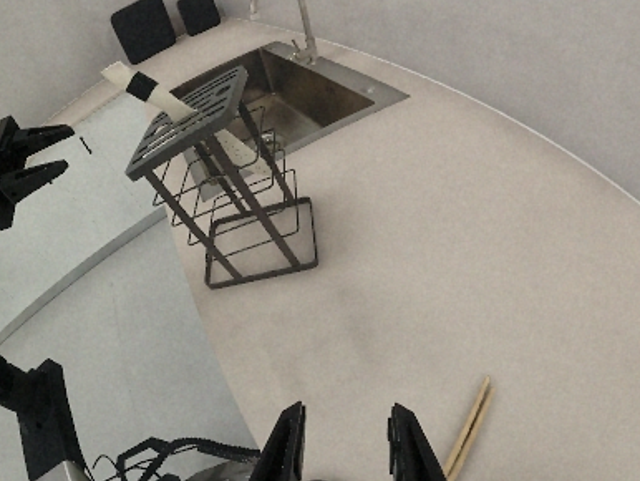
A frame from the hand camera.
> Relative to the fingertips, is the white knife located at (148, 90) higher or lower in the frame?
higher
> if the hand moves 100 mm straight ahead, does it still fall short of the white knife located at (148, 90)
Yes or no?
yes
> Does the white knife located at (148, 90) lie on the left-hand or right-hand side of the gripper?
left
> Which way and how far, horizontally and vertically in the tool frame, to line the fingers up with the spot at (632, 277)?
right by 352 mm / down by 54 mm
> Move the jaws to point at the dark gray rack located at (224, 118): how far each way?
left by 97 mm / up by 104 mm
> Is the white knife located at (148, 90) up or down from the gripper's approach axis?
up
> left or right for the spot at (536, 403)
right
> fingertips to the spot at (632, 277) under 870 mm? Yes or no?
yes
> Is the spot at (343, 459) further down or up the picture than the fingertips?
down
